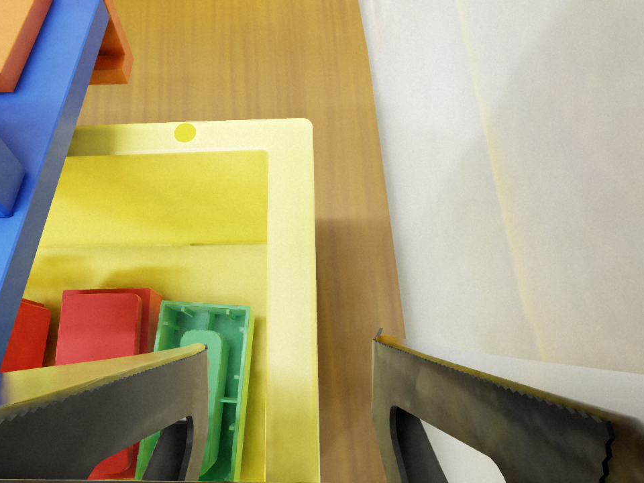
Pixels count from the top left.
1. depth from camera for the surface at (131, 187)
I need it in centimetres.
13.0
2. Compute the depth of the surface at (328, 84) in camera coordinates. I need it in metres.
0.214
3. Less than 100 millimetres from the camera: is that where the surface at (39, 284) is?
No.
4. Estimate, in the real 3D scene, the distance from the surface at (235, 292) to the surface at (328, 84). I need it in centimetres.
10.7
